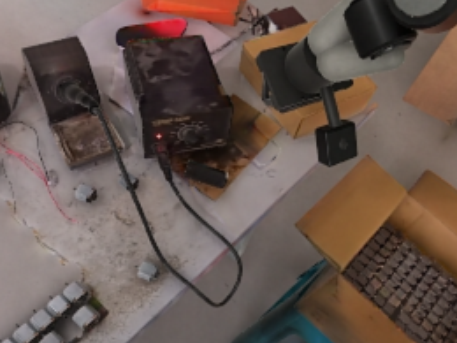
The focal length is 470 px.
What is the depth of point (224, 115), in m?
0.605
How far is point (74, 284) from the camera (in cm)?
51.5
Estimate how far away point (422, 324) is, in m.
0.856
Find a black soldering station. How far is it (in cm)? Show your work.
Location: (180, 85)
Edges: (165, 37), (193, 151)
Size in the image = sqrt((193 - 165)^2 + (151 - 37)^2) = 117 px
Physical size: about 16.1 cm
Distance from the camera = focal length * physical size / size in the image = 470 * 16.1 / 117 = 64.7 cm
